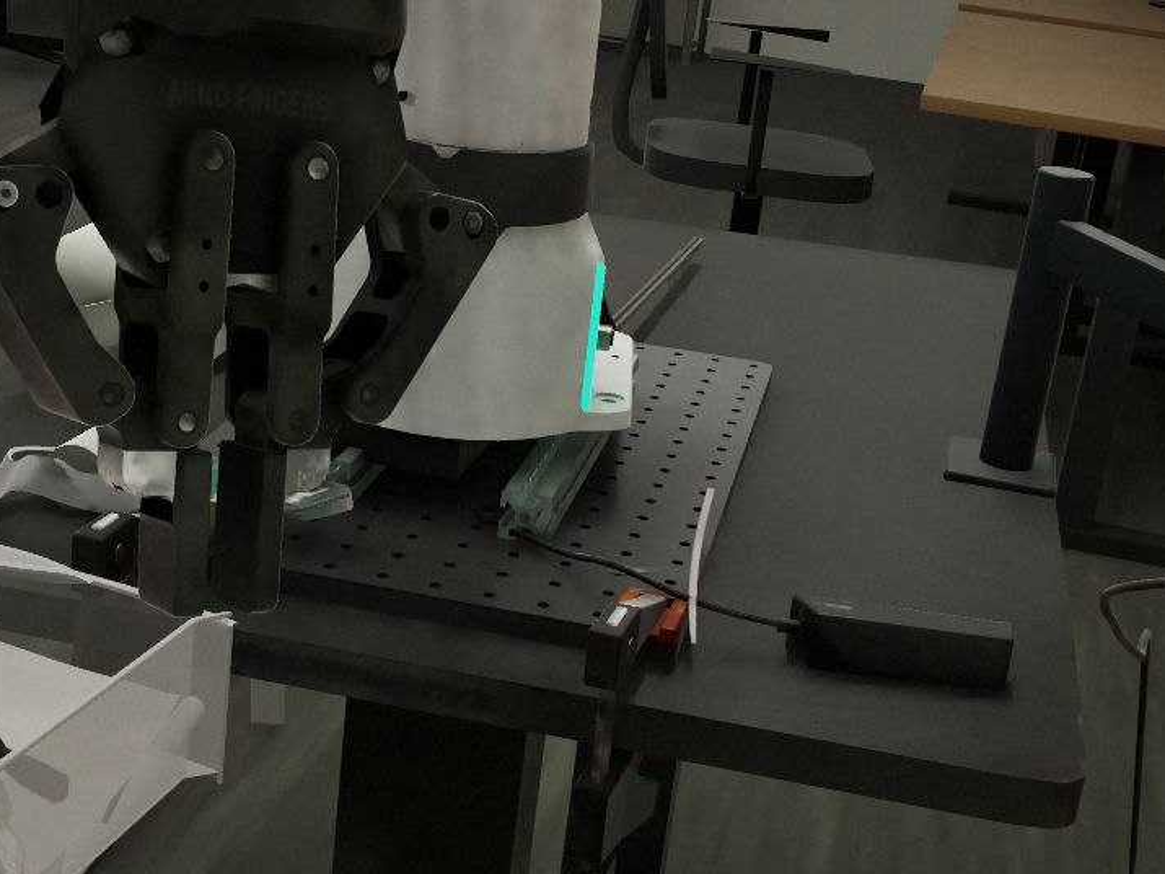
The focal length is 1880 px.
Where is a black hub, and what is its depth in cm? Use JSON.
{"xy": [826, 633], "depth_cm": 83.8}
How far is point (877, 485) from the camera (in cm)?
108.8
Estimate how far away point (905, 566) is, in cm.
97.4
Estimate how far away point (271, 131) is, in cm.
41.3
